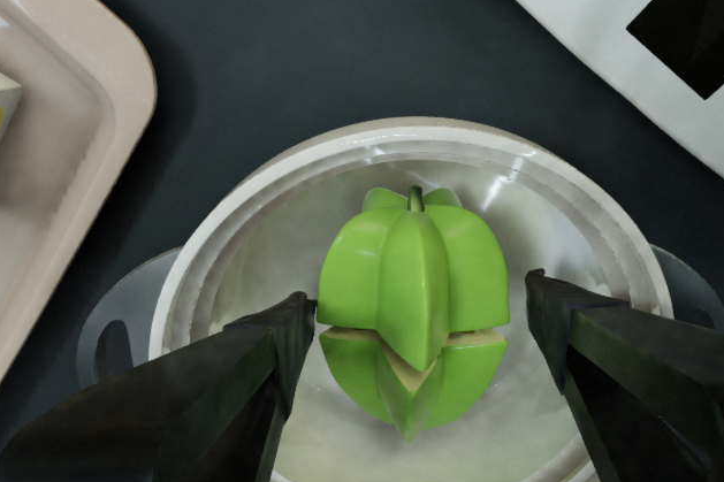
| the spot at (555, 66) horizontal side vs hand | right |
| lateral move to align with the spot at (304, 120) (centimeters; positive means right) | -3.0 |
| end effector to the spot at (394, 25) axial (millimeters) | 36 |
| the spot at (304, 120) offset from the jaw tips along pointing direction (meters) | 0.032 |
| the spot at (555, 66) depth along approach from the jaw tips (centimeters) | 3.5 |
